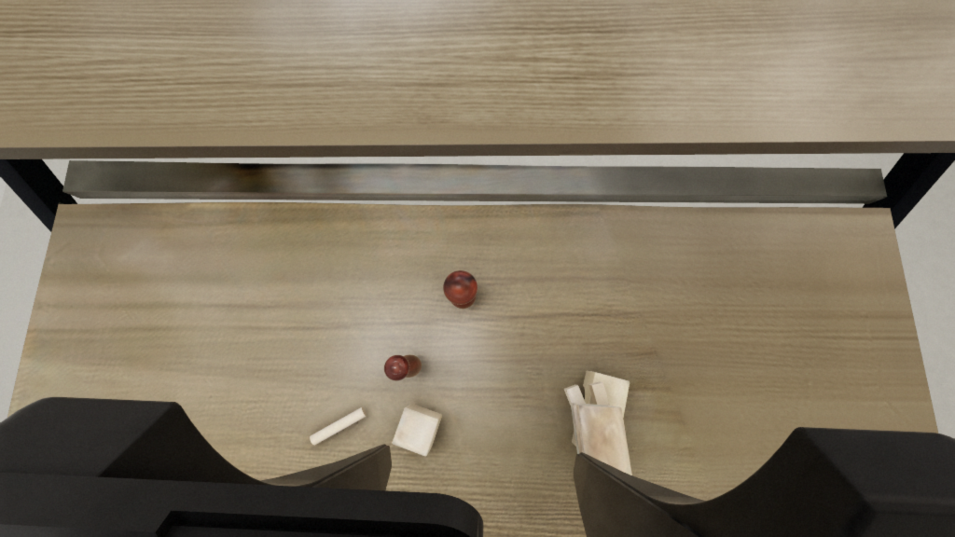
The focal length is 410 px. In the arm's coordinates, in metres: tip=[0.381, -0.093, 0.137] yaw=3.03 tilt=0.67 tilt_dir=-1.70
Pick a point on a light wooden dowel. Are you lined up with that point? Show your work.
Light wooden dowel: pixel (343, 425)
Going straight down, the gripper lands at: (481, 398)
Error right in the picture ≈ -0.115 m
Error up in the picture ≈ -0.026 m
Picture right, in the arm's axes = (cos(yaw), sin(yaw)) = (cos(3.03), sin(3.03)) = (-0.994, 0.111)
Picture up, in the arm's axes = (-sin(yaw), cos(yaw)) = (-0.111, -0.994)
Move = error right * picture right + error up * picture up = -0.115 * (-0.994, 0.111) + (-0.026) * (-0.111, -0.994) = (0.117, 0.013) m
New position = tip + move = (0.381, -0.093) + (0.117, 0.013) = (0.498, -0.080) m
Length of the move = sqrt(0.117^2 + 0.013^2) = 0.118 m
Lined up (within 0.02 m)? 0.118 >= 0.02, so no
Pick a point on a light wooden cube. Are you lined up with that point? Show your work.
Light wooden cube: pixel (410, 425)
Going straight down, the gripper lands at: (481, 398)
Error right in the picture ≈ -0.055 m
Error up in the picture ≈ -0.020 m
Picture right, in the arm's axes = (cos(yaw), sin(yaw)) = (cos(3.03), sin(3.03)) = (-0.994, 0.111)
Picture up, in the arm's axes = (-sin(yaw), cos(yaw)) = (-0.111, -0.994)
Move = error right * picture right + error up * picture up = -0.055 * (-0.994, 0.111) + (-0.020) * (-0.111, -0.994) = (0.057, 0.014) m
New position = tip + move = (0.381, -0.093) + (0.057, 0.014) = (0.438, -0.079) m
Length of the move = sqrt(0.057^2 + 0.014^2) = 0.059 m
Lined up (within 0.02 m)? 0.059 >= 0.02, so no
